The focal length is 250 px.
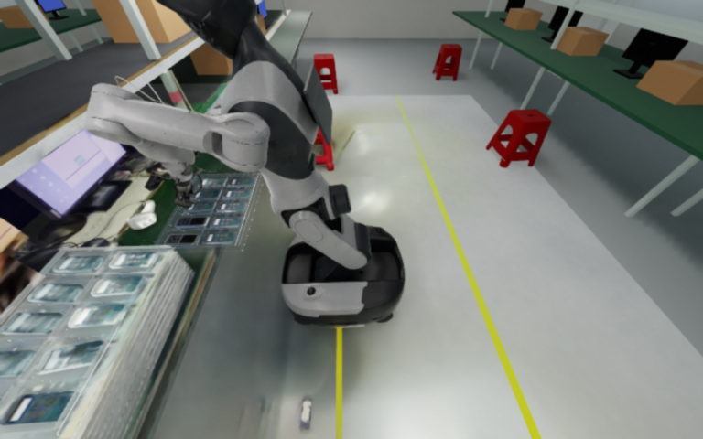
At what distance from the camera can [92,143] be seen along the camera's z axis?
42.67 inches

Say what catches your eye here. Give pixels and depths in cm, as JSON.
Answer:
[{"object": "clear plastic tray", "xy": [66, 380], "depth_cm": 55.8}, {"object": "white handheld scanner", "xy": [142, 221], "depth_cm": 103.8}, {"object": "rectangular electronic gadget", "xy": [15, 363], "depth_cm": 58.5}, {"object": "pale board", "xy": [137, 185], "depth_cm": 122.9}]

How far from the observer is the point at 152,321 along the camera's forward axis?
0.724 m

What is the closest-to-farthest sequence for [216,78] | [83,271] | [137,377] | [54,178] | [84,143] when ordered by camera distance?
[137,377] → [83,271] → [54,178] → [84,143] → [216,78]

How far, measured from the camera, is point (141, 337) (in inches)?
26.93

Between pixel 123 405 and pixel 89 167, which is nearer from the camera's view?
pixel 123 405

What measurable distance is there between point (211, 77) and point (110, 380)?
246.8cm

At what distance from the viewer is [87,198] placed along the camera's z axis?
44.23 inches

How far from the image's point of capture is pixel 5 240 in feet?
2.559

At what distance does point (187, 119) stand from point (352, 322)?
1224 millimetres

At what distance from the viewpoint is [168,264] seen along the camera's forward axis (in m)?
0.799

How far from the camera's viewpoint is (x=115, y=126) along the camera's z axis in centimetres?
56.2

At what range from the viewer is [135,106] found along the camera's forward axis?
56.2 cm

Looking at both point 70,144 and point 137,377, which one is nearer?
point 137,377

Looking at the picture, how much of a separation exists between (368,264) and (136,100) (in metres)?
1.328

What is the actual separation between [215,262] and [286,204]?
0.983 m

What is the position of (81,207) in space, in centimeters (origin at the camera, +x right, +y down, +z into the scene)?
(-118.9, -5.5, 111.4)

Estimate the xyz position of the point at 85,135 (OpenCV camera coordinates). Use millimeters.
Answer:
(-1112, -350, 1055)
